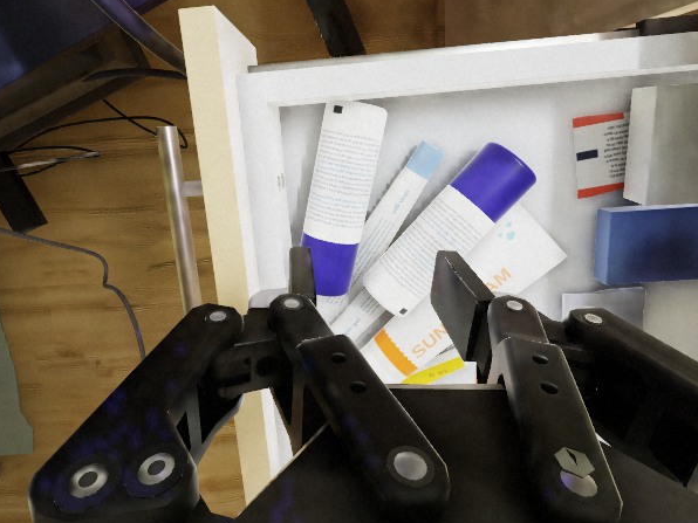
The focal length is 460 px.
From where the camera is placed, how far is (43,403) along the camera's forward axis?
3.741 ft

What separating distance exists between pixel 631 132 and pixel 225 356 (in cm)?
29.1

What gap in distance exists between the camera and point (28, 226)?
0.95m

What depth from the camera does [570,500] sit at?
7.0 centimetres

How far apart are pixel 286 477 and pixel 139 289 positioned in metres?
1.10

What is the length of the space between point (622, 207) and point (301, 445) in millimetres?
290

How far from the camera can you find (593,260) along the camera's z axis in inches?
12.90

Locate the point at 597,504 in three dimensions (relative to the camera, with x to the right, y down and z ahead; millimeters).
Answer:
(35, 34, 70)

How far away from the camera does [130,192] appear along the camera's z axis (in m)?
1.00

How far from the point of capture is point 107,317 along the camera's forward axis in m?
1.08

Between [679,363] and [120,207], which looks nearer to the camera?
[679,363]

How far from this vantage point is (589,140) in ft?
0.99

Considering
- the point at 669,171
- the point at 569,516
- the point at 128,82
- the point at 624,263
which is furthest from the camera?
the point at 128,82

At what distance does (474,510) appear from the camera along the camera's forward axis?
2.86 inches

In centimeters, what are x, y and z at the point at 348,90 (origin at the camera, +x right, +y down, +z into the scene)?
(-0.1, -9.2, 24.4)

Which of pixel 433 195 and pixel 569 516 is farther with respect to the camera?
pixel 433 195

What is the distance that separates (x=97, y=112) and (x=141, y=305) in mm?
449
